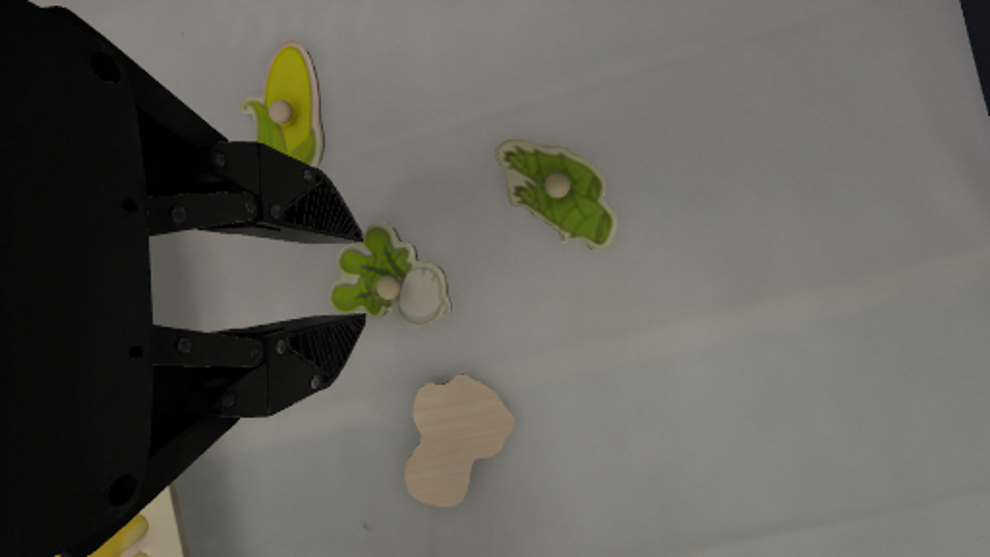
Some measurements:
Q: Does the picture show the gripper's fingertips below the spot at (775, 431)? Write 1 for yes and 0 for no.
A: 0
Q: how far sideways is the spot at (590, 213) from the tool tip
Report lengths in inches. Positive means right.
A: +4.7
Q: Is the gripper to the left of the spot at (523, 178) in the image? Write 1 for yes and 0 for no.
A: 1
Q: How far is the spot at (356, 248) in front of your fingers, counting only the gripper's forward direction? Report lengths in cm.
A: 3.9
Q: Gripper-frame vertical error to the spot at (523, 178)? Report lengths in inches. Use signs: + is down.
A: -2.3
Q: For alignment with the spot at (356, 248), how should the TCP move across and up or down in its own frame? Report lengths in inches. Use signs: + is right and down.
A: [-0.4, -0.9]
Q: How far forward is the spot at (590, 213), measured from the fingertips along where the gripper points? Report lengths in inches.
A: 1.5
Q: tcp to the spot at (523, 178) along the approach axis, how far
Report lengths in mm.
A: 38
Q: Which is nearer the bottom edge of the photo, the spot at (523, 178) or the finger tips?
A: the finger tips
